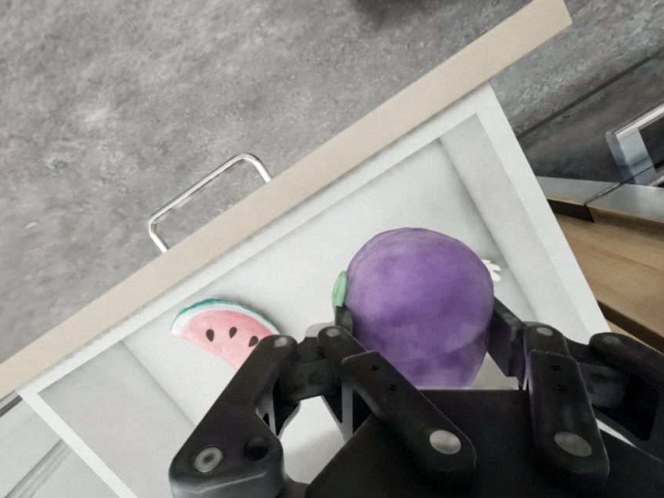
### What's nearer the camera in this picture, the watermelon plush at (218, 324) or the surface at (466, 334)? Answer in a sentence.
When the watermelon plush at (218, 324) and the surface at (466, 334) are compared by distance to the camera, the closer is the surface at (466, 334).

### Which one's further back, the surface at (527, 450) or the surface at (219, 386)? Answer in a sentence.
Depth comparison of the surface at (527, 450) and the surface at (219, 386): the farther is the surface at (219, 386).

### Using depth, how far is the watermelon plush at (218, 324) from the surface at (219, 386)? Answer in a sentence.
The actual distance between the watermelon plush at (218, 324) and the surface at (219, 386) is close to 0.110 meters.

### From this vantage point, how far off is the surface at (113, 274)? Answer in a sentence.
Looking through the camera, the surface at (113, 274) is about 1.100 meters away.

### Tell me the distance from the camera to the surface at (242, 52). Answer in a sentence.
From where the picture was taken, the surface at (242, 52) is about 0.921 meters away.

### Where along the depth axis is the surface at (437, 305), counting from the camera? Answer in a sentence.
The z-distance from the camera to the surface at (437, 305) is 0.126 meters.

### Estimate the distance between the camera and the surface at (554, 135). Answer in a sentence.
The distance between the lens and the surface at (554, 135) is 0.690 meters.

